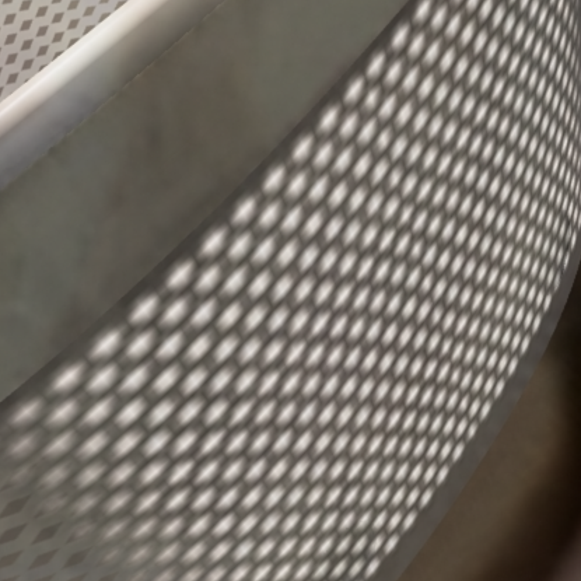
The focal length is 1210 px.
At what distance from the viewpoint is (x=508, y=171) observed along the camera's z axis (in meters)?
0.316

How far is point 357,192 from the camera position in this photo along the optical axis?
260mm

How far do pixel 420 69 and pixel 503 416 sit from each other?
139 mm

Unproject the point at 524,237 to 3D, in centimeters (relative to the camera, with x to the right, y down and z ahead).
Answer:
(6.5, -1.5, 33.9)

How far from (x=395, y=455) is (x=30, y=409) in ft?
0.425

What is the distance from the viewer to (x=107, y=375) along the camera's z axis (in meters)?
0.221

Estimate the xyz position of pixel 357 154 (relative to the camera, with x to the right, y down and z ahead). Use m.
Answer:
(0.014, -0.029, 0.255)

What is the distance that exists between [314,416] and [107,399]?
0.068 m

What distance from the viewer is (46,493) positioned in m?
0.228

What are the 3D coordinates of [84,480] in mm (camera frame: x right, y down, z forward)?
(-39, 36, 232)

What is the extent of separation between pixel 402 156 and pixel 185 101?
8.1cm

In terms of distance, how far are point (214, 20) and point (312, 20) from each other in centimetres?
2.7

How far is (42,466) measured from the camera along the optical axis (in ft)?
0.731

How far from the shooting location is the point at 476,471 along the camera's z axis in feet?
1.220

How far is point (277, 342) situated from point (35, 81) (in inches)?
3.87

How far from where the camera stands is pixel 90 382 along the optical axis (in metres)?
0.218

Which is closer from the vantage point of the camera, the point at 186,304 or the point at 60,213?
the point at 60,213

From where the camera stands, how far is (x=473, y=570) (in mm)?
351

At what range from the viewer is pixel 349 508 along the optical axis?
30.9 cm
